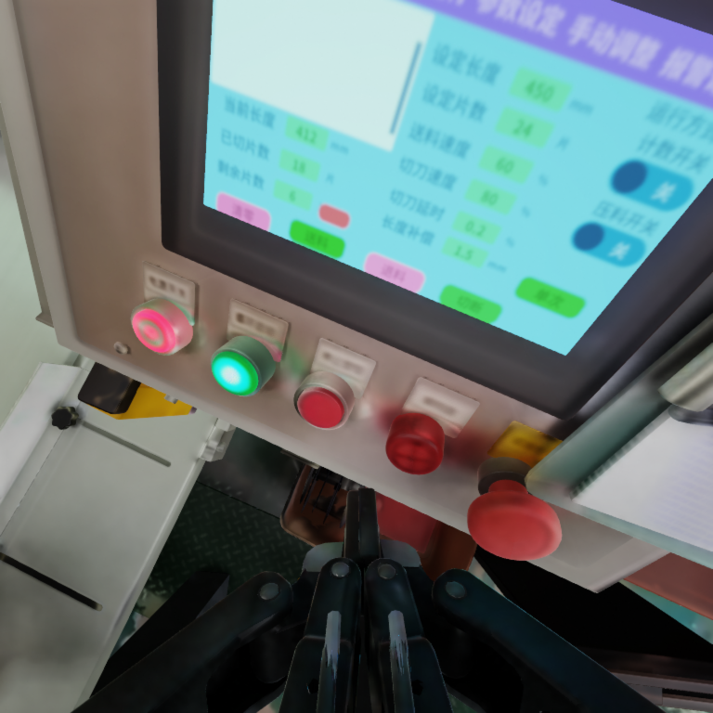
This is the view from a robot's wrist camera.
### Camera-to-pixel (635, 277) range? Answer in a sentence.
From the viewpoint of this photo, pixel (635, 277) is 0.113 m away.

### Which one is farther, camera-wise: the red emergency stop near (512, 527) or the lit pink button near (162, 336)? Answer in a sentence.
Between the lit pink button near (162, 336) and the red emergency stop near (512, 527), the one that lies farther from the camera is the lit pink button.

### Tell me the depth offset from pixel (304, 670) to the plain red button near (331, 408). Answer in a sentence.
From the camera, the plain red button near (331, 408) is more distant than pixel (304, 670) by 0.102 m.

### Can you tell how far the green push button near (236, 375) is from the camera? Answer in a sentence.
Looking through the camera, the green push button near (236, 375) is about 0.170 m away.

### So which is further, pixel (333, 101) or pixel (675, 532)? Answer in a sentence.
Of pixel (333, 101) and pixel (675, 532), the one farther from the camera is pixel (675, 532).

